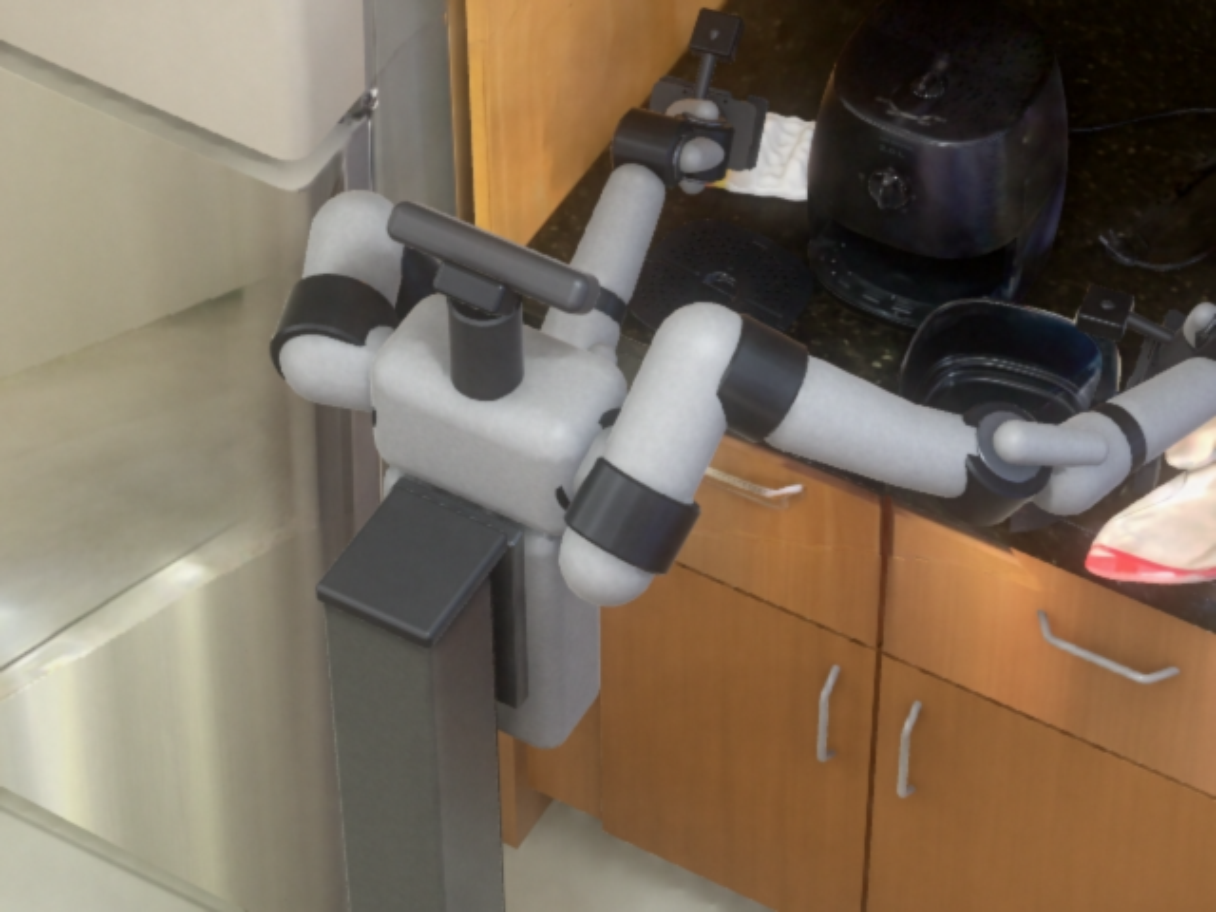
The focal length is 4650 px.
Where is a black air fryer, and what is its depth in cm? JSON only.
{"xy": [922, 88], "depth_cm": 419.0}
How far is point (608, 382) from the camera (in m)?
3.747
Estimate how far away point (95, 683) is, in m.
4.838
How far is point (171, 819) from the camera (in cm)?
493.4
